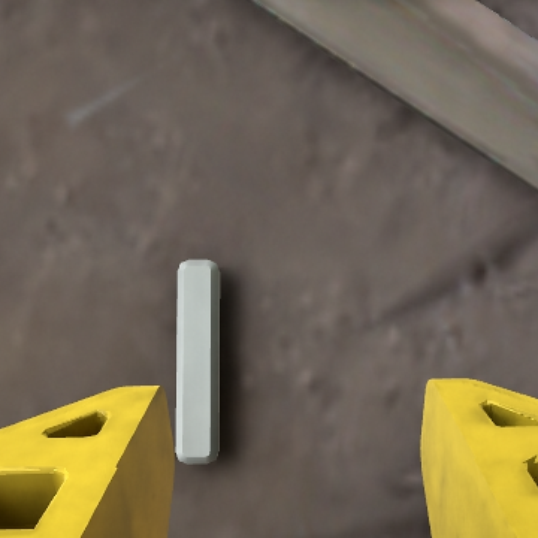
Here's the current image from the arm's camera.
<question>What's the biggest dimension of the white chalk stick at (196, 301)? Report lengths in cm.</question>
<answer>3.4 cm</answer>
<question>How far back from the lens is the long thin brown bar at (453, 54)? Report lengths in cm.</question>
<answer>15.5 cm</answer>
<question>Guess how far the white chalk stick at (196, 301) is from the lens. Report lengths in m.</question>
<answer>0.145 m</answer>
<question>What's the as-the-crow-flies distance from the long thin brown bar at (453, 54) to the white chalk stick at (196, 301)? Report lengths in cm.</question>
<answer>6.5 cm</answer>
